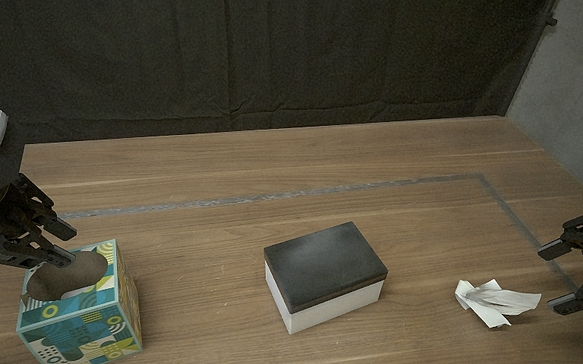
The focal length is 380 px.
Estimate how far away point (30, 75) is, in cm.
82.7
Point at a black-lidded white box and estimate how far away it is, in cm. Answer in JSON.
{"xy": [357, 265], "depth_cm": 57.9}
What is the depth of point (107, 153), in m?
0.911
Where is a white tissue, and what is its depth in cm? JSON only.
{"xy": [526, 302], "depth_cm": 55.4}
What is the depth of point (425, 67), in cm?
96.9
